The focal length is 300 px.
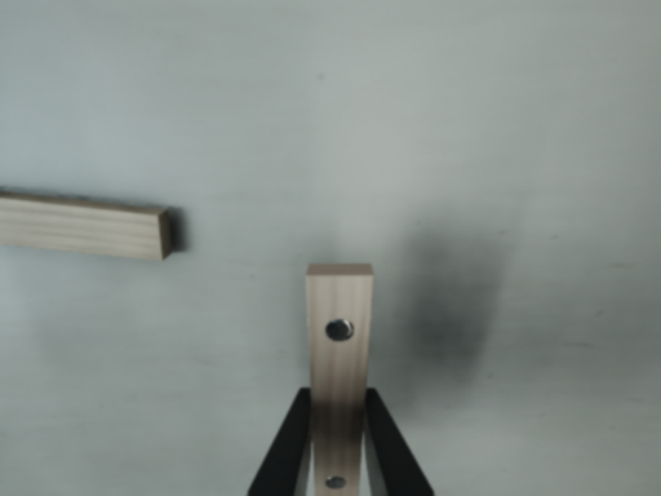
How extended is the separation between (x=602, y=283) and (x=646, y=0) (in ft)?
0.328

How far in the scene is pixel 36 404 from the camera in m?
0.148

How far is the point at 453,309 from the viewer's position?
133 millimetres

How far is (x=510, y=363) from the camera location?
14.6 centimetres

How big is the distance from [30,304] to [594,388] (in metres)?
0.265

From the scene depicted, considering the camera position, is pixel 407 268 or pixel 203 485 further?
pixel 203 485

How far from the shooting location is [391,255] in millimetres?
122

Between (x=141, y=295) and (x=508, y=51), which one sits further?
(x=141, y=295)

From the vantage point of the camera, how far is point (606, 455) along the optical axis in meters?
0.174

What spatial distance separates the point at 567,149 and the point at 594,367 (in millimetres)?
111

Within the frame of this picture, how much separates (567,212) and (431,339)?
0.075 meters

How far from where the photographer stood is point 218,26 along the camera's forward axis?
0.300 ft

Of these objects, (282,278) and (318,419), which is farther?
(282,278)

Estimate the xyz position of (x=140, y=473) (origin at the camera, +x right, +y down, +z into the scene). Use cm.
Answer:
(-10.6, 12.6, 16.9)

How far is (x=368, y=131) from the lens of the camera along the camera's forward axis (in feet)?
0.341

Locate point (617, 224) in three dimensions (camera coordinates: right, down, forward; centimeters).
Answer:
(11.3, -0.9, 11.9)

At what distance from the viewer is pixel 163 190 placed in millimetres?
110

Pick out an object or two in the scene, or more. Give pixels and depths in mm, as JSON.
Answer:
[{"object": "wooden stick", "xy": [345, 333], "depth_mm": 85}]
